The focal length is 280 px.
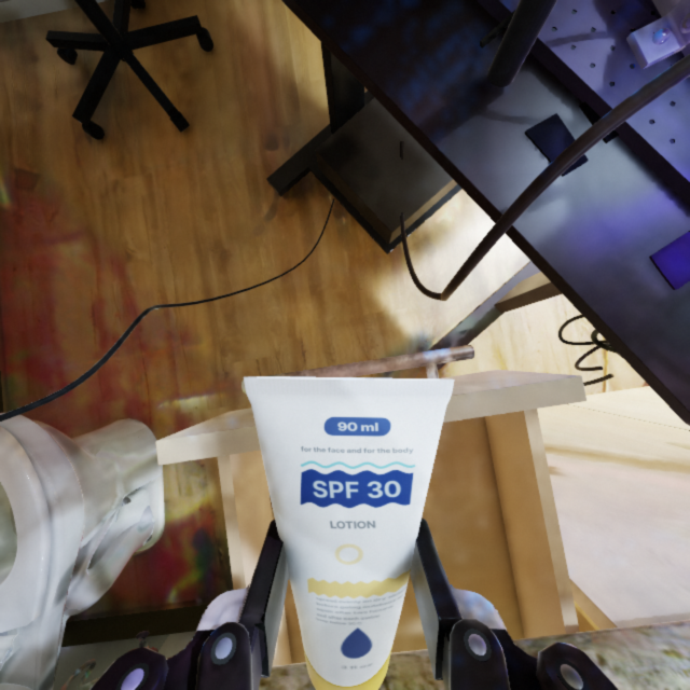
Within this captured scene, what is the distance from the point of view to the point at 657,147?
0.258m

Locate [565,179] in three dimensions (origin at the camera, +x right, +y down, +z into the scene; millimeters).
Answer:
(214, -160, 272)

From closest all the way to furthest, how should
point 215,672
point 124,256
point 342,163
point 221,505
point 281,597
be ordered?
point 215,672 < point 281,597 < point 342,163 < point 221,505 < point 124,256

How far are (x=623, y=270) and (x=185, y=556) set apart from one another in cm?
134.6

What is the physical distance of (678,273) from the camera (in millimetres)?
261

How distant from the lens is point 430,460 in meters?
0.089

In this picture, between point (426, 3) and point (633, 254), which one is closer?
point (633, 254)

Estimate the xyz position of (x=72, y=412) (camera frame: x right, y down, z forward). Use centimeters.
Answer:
(-98.7, 24.4, 101.9)

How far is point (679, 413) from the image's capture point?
10.47 inches

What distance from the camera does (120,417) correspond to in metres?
1.010

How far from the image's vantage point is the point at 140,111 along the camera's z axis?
107.0cm

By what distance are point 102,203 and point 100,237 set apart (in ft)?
0.435

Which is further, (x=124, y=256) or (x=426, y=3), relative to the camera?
(x=124, y=256)

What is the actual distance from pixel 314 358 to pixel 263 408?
912mm

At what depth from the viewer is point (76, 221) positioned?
105.8 cm

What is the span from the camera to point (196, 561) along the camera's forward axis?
971 millimetres

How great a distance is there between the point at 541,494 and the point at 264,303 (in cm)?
94.6
